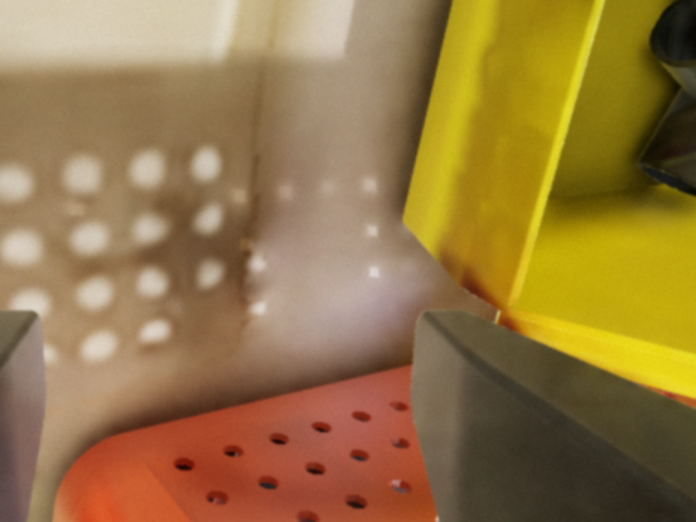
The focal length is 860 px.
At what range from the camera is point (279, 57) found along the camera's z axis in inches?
6.63

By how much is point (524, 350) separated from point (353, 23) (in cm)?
12.2

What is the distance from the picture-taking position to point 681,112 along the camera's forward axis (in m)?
0.256

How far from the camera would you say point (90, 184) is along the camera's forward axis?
15.2 centimetres

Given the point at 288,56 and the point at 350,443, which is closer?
the point at 288,56

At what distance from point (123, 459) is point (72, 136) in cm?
6.6

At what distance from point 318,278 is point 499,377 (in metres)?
0.141

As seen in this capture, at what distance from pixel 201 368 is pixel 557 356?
133mm

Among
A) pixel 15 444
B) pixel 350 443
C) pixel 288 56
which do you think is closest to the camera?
pixel 15 444

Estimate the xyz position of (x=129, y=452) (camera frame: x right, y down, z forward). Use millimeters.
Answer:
(-44, 39, 173)

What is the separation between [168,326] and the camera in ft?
0.589

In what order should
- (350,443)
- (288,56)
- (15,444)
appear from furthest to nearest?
(350,443) > (288,56) > (15,444)

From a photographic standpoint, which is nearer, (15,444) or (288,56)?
(15,444)

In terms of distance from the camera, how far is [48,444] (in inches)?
6.77

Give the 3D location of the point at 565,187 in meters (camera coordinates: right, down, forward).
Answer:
(0.058, -0.021, 0.248)

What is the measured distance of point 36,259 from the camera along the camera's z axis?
0.151 meters

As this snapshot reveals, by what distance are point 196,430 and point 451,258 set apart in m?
0.065

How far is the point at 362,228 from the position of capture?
0.206 m

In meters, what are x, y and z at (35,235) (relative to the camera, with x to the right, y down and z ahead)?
(-0.056, -0.004, 0.149)

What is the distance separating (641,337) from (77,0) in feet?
0.393

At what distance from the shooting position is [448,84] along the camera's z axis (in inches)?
7.58

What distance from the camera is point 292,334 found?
206 mm
